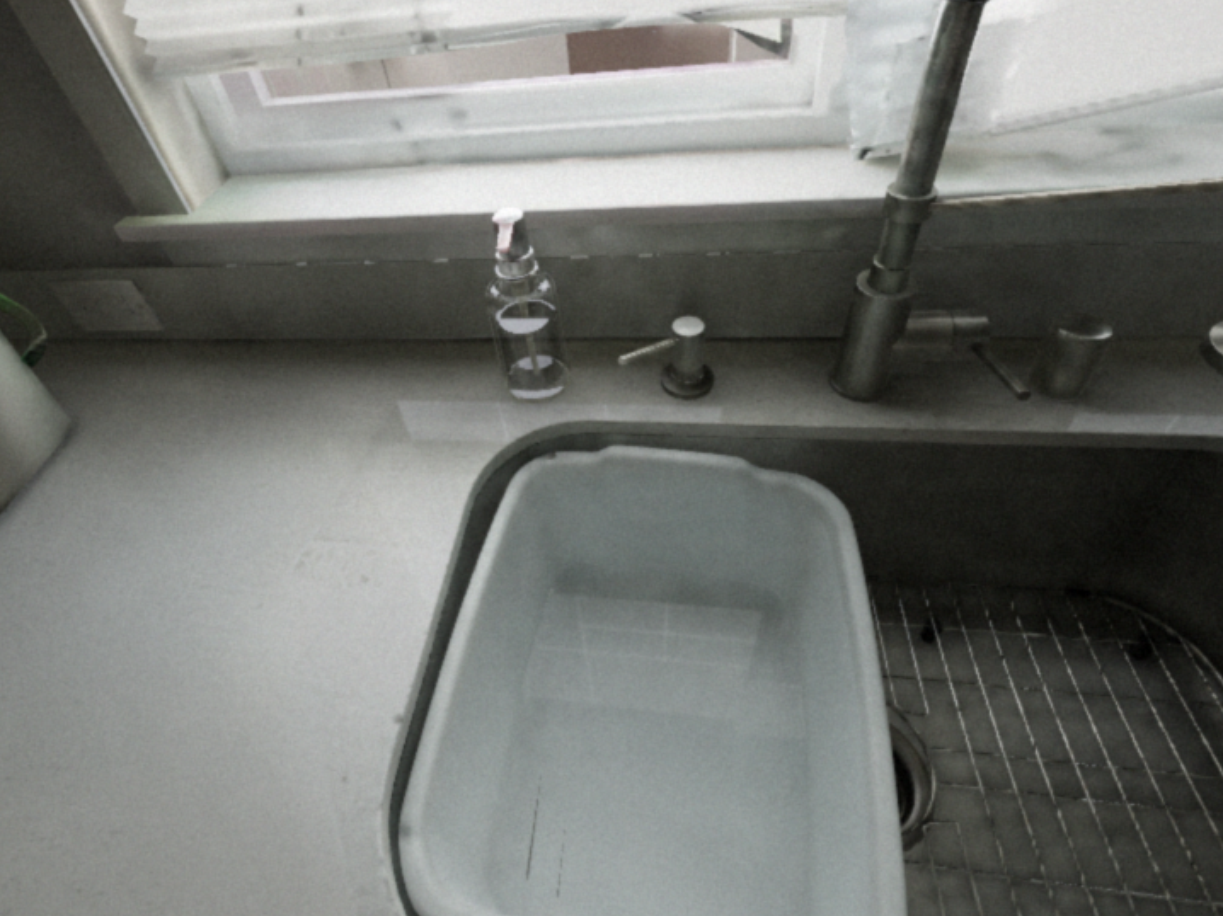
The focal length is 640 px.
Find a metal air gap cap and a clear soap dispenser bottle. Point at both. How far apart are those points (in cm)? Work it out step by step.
Metal air gap cap: pixel (1065, 339), depth: about 53.3 cm
Clear soap dispenser bottle: pixel (530, 332), depth: about 57.9 cm
Gap across the image: about 44.9 cm
Depth gap = 57.9 - 53.3 = 4.6 cm
Distance = sqrt(gap across the image^2 + depth gap^2) = sqrt(44.9^2 + 4.6^2) = 45.1 cm
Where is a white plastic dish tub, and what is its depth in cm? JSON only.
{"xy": [619, 755], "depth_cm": 56.8}
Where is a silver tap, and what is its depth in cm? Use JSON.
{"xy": [866, 331], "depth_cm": 54.3}
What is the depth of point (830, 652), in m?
0.528
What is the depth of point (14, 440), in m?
0.624
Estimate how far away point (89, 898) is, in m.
0.376
